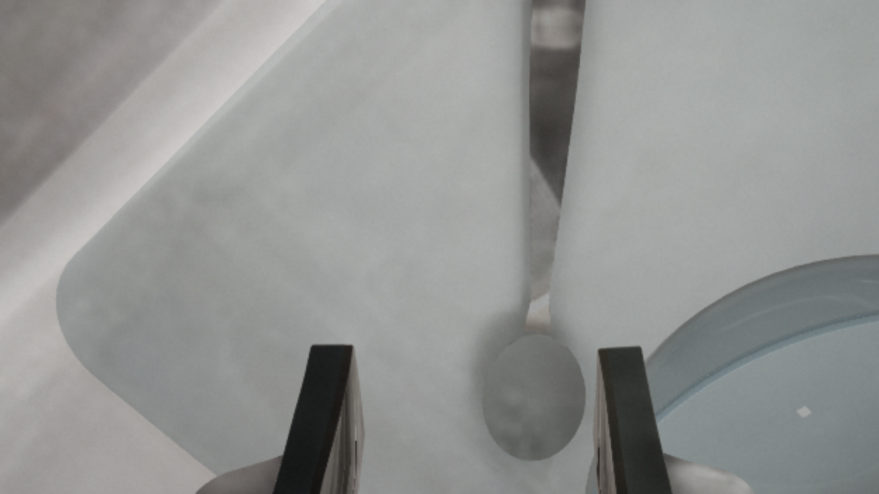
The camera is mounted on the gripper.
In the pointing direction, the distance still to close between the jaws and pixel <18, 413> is 4.0 cm.
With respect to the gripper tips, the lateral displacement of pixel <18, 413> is 10.7 cm to the left.
